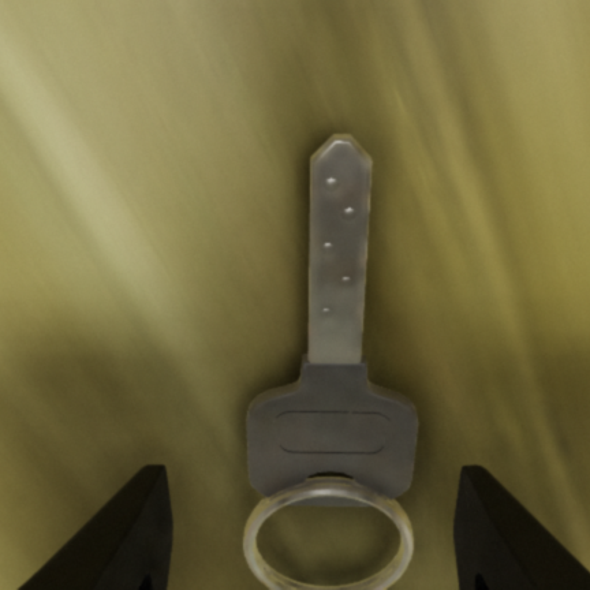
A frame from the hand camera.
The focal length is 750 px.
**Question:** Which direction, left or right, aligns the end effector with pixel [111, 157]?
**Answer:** left

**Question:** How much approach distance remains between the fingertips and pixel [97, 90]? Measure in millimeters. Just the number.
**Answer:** 10

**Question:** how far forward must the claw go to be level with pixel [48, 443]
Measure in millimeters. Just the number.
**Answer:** 10

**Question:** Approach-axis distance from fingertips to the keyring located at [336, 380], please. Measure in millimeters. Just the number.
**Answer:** 6

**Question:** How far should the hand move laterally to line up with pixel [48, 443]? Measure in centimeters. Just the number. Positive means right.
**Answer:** -4.2

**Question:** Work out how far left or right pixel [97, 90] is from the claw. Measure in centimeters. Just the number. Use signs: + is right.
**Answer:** -2.6

